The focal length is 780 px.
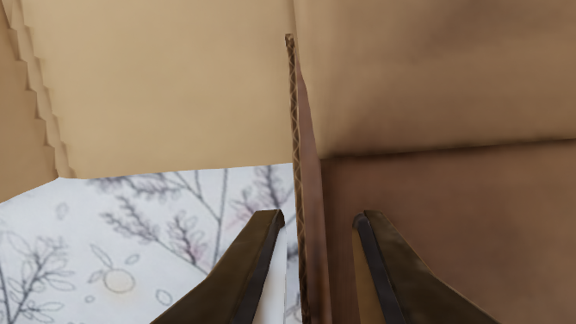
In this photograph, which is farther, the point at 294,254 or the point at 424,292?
the point at 294,254

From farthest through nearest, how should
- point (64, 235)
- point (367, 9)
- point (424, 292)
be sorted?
point (64, 235)
point (367, 9)
point (424, 292)

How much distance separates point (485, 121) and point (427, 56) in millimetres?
23

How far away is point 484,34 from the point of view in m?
0.18

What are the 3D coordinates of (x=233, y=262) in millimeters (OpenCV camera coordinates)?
(-8, 15, 119)

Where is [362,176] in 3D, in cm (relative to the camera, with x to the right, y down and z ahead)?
(1.9, 0.4, 19.3)

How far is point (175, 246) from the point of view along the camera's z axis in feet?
0.71

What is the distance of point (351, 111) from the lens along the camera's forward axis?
0.619ft

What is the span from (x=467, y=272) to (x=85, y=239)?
0.340 ft

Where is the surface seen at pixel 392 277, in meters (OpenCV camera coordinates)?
(0.015, 0.017, 0.113)

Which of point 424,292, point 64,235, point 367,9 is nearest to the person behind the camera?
point 424,292

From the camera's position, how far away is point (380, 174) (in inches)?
7.60

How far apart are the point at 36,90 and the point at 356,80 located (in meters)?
0.08

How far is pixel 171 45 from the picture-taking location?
7.07 inches

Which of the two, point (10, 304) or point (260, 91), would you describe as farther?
point (10, 304)

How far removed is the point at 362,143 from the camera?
0.635 ft

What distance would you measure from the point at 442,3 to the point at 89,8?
0.260 feet

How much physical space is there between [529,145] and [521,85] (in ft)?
0.06

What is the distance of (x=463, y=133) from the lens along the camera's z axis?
19.2cm

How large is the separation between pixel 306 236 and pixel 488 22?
3.08 inches

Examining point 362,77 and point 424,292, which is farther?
point 362,77

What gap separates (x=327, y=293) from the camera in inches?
6.71

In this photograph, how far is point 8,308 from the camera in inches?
9.07
